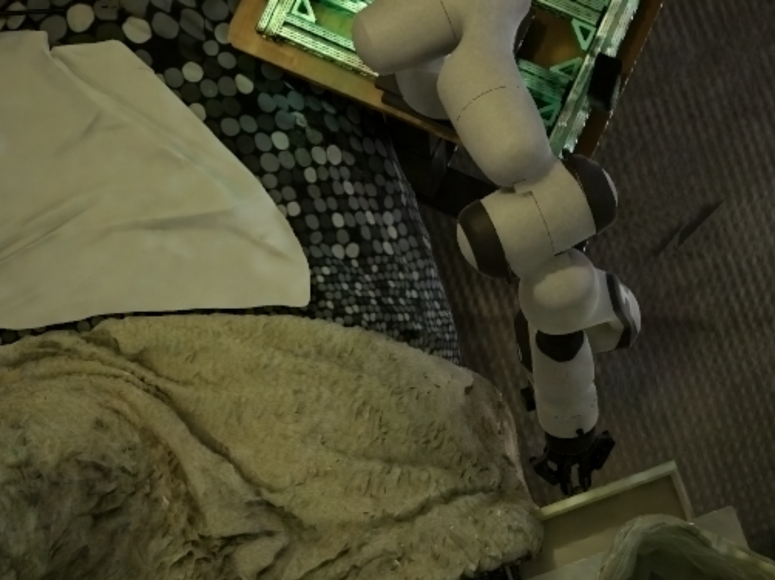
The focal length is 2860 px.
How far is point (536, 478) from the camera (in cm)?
491.2
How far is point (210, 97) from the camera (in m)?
4.284
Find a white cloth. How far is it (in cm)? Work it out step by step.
Location: (8, 205)
Edge pixels: (79, 45), (106, 313)
Apparent span = √((106 - 79)² + (313 - 45)²) = 269 px
True span ≈ 40.7 cm
Depth = focal length × true span / apparent span = 2860 × 40.7 / 269 = 432.7 cm
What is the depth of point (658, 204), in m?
4.986
